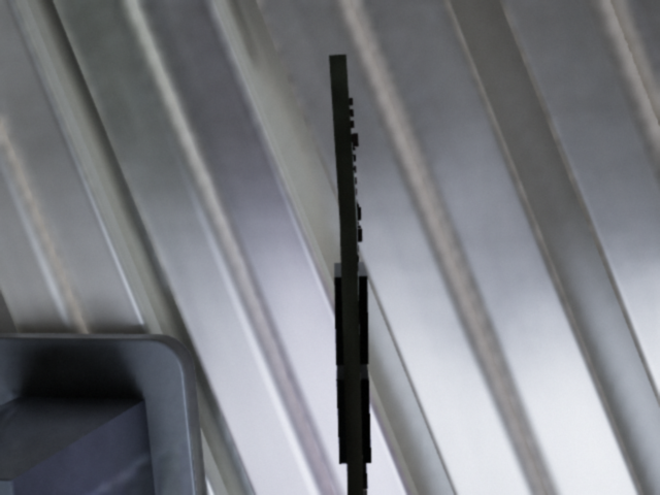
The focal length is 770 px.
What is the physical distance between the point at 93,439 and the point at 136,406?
1.4 cm

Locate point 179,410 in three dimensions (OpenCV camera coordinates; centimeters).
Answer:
(-3.0, 3.3, 15.3)

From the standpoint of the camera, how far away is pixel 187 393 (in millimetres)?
152

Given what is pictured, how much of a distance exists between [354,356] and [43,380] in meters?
0.116

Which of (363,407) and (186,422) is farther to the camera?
(186,422)

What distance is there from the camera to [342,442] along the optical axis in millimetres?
81

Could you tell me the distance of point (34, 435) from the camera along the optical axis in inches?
5.46

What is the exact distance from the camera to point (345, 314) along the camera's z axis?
0.066 metres

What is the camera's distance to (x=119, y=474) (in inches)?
5.75

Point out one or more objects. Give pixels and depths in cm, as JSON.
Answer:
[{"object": "memory module", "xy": [359, 401], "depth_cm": 6.7}]

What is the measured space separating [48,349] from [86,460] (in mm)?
33

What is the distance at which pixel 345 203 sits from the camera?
0.065 m

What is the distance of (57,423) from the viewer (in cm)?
14.5

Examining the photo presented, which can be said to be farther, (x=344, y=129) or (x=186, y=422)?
(x=186, y=422)

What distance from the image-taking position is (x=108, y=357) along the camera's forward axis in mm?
156

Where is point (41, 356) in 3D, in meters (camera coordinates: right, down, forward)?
(-0.061, 0.023, 0.161)
